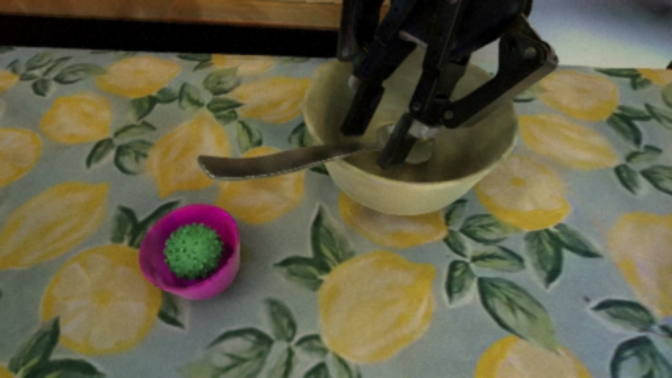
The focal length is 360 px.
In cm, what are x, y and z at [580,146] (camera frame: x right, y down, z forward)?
(21.5, -3.7, 31.5)

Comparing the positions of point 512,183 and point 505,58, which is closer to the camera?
point 505,58

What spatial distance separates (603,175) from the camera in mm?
293

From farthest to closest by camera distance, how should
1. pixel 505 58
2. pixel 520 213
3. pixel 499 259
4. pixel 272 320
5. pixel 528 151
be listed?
pixel 528 151
pixel 520 213
pixel 499 259
pixel 272 320
pixel 505 58

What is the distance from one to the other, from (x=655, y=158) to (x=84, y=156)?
48.4 centimetres

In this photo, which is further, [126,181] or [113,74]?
[113,74]

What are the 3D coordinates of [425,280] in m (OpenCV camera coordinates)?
(0.061, 0.061, 0.242)

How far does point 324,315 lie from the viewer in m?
0.227

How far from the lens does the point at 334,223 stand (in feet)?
0.880

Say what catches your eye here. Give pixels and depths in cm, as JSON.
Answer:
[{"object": "green spiky ball", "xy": [183, 256], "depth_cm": 21.6}, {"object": "silver spoon", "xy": [234, 166], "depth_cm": 16.4}]

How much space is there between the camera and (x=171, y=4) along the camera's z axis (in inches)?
14.32

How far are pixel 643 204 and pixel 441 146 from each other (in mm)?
157

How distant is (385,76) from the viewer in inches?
9.52

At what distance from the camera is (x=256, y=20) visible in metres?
0.370

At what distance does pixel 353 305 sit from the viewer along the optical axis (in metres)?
0.231

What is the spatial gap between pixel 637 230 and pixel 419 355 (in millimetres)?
190

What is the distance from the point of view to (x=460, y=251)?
0.255 m

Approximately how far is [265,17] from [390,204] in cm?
25.1
